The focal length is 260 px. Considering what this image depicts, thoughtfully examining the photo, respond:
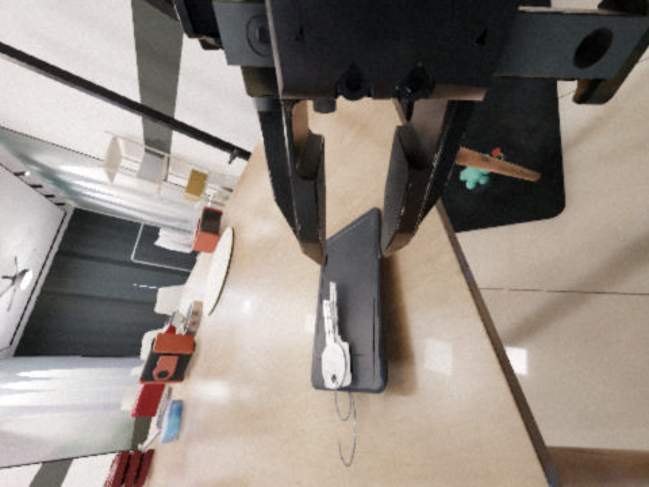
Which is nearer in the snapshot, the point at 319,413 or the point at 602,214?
the point at 319,413

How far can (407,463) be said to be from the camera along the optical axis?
0.374 feet

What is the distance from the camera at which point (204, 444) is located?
36.8cm

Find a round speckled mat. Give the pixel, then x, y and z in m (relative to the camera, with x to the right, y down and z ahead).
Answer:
(214,302), at (-0.217, 0.117, 0.532)

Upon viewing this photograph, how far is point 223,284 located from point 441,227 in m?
0.470

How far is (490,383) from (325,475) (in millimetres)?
123

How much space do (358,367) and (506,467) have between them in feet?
0.223

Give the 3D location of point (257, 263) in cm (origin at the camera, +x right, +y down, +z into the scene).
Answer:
(-9.4, 2.8, 38.0)

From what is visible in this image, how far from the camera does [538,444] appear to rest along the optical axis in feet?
0.269

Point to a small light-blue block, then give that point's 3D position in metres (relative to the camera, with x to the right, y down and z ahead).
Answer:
(172,426), at (-0.286, 0.348, 0.512)

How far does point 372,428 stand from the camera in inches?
5.33

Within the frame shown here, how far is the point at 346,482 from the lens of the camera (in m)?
0.141

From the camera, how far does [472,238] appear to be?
893 millimetres

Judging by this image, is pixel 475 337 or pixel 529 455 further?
pixel 475 337

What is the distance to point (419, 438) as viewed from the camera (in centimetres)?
11.2

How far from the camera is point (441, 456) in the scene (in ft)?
0.337

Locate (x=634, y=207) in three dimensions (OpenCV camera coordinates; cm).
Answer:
(73.7, -8.5, 57.0)

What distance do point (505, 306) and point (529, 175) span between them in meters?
0.397

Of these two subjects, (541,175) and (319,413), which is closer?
(319,413)
